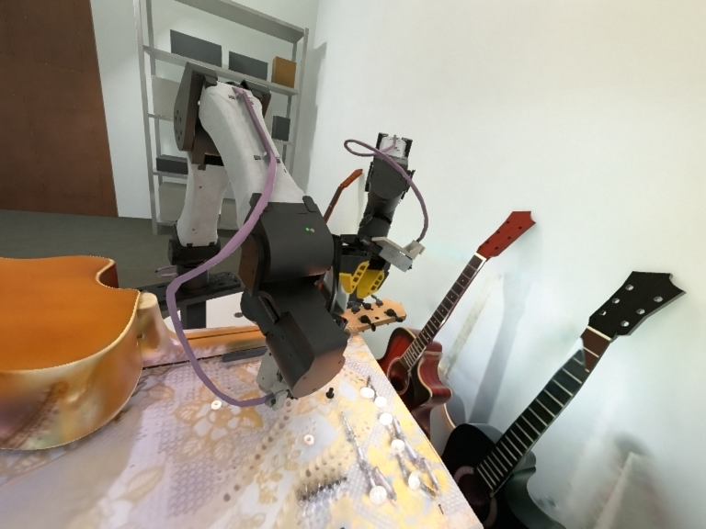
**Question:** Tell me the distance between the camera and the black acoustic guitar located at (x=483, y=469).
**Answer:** The distance from the camera to the black acoustic guitar located at (x=483, y=469) is 66.1 cm.

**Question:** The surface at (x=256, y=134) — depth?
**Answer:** The distance from the camera to the surface at (x=256, y=134) comes out to 29.7 cm.

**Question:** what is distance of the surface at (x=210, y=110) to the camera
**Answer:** Along the camera's viewing axis, the surface at (x=210, y=110) is 30.9 cm out.

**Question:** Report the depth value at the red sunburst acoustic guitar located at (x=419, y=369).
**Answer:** The z-distance from the camera to the red sunburst acoustic guitar located at (x=419, y=369) is 91.2 cm.

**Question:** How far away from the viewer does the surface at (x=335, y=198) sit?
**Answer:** The camera is separated from the surface at (x=335, y=198) by 168.9 cm.

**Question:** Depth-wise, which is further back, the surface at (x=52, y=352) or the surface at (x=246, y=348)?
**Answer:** Of the surface at (x=52, y=352) and the surface at (x=246, y=348), the one sitting further away is the surface at (x=246, y=348).

